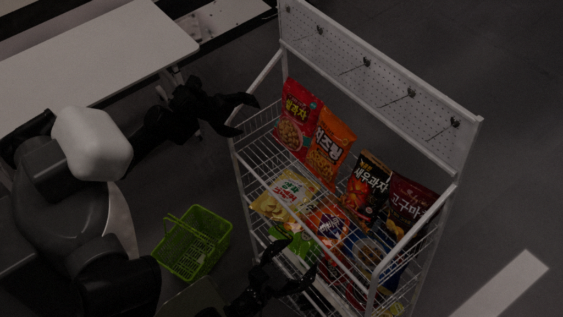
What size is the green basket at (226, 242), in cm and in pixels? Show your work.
Real size: about 35.1 cm
Edges: (170, 271), (210, 210)
Size in the image = sqrt((210 - 170)^2 + (271 - 210)^2) = 73 px
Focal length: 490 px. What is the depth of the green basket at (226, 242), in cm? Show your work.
Distance = focal length * real size / size in the image = 490 * 35.1 / 73 = 235.6 cm
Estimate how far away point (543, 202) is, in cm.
249.9
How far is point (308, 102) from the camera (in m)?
1.586
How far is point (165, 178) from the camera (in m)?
2.794
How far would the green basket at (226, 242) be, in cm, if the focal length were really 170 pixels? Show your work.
Distance = focal length * real size / size in the image = 170 * 35.1 / 73 = 81.7 cm
